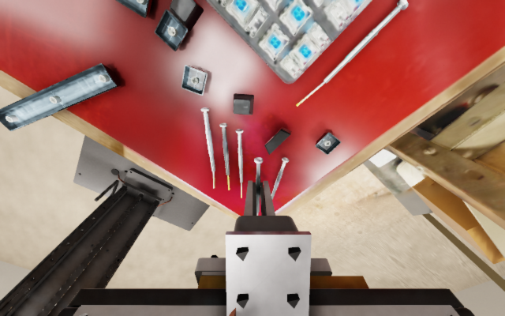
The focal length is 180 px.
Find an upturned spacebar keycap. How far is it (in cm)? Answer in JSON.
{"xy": [101, 81], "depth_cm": 14.4}
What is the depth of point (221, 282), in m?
0.08
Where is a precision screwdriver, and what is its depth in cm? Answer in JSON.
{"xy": [225, 150], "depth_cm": 17.5}
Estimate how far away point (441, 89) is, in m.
0.15
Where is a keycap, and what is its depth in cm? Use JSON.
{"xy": [173, 29], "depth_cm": 12.4}
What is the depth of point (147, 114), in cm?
16.3
